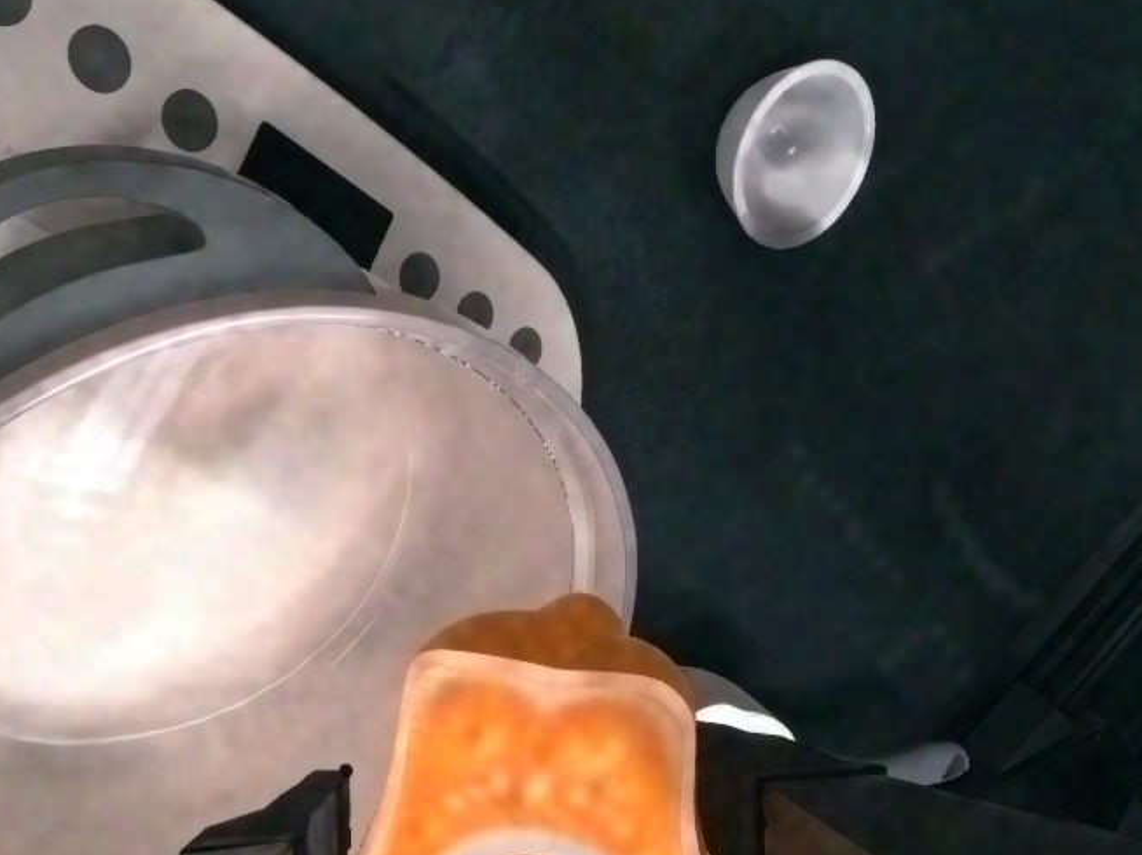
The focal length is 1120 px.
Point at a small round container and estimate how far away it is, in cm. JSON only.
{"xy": [784, 138], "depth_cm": 25.5}
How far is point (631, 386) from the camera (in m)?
0.275
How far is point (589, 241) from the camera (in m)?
0.246
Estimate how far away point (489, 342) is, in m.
0.134
